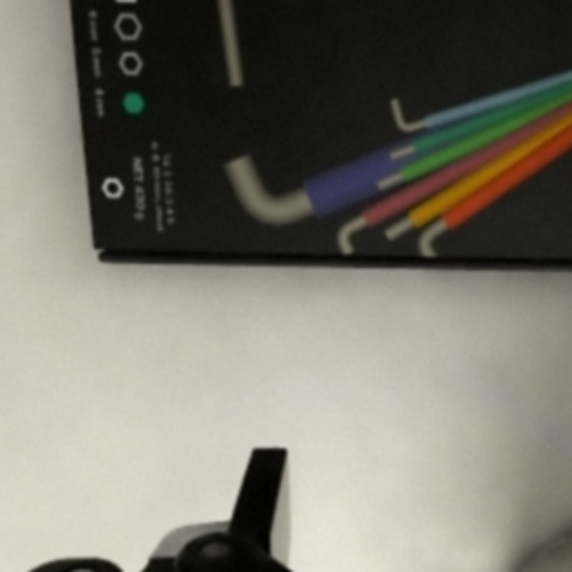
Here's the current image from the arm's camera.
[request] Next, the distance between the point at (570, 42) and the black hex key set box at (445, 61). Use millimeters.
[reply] 33 millimeters
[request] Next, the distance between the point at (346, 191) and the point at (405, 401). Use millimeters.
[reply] 82 millimeters
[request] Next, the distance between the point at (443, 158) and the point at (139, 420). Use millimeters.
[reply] 135 millimeters
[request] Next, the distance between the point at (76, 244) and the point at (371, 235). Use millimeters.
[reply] 98 millimeters
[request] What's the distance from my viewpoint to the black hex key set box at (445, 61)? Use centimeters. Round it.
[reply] 20 centimeters
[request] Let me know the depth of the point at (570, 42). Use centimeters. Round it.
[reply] 20 centimeters
